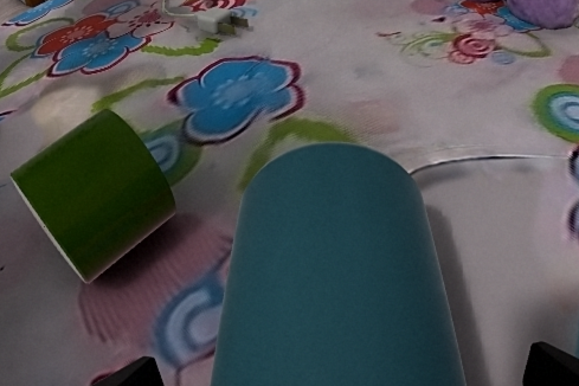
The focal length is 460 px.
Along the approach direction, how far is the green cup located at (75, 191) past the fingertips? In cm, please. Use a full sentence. Looking down the gripper's axis, the fingertips are behind the green cup located at (75, 191) by 4.7 cm.
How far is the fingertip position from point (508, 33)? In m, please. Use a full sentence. Point (508, 33) sits 0.274 m from the gripper's fingertips.
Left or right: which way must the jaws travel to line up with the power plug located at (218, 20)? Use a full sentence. Aligning the TCP with the power plug located at (218, 20) requires a shift to the left.
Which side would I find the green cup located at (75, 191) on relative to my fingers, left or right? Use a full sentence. The lateral correction needed for the green cup located at (75, 191) is to the left.
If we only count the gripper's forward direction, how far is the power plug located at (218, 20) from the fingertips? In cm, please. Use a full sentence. Depth-wise, along the approach, the power plug located at (218, 20) lies in front of the fingers by 24.0 cm.
